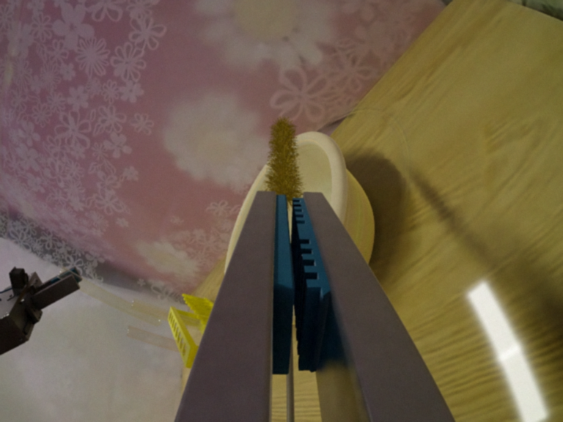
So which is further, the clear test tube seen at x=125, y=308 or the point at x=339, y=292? Farther: the clear test tube seen at x=125, y=308
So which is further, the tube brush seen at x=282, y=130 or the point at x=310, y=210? Farther: the tube brush seen at x=282, y=130
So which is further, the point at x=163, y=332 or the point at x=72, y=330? Farther: the point at x=163, y=332
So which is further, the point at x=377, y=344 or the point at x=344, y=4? Farther: the point at x=344, y=4
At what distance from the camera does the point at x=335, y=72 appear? Maybe 0.334 m.
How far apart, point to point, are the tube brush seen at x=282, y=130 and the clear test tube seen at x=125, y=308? Best guess: 0.341 m.
